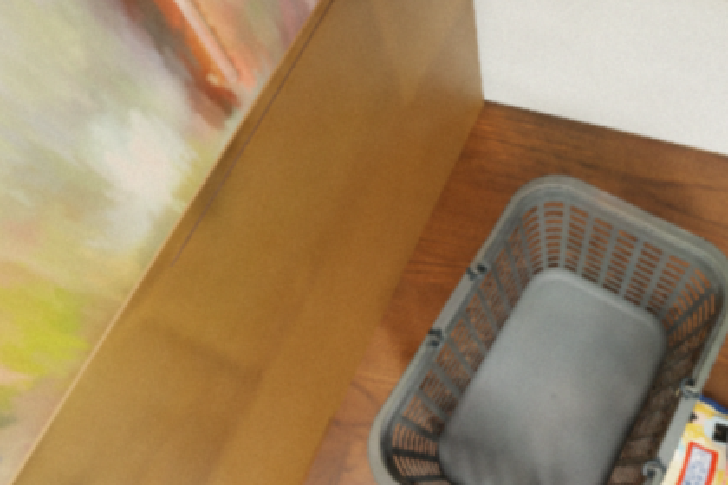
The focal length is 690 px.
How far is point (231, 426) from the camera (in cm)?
74.9
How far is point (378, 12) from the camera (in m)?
0.770
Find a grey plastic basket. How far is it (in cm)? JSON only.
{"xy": [564, 411], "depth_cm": 100.9}
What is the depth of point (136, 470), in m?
0.604
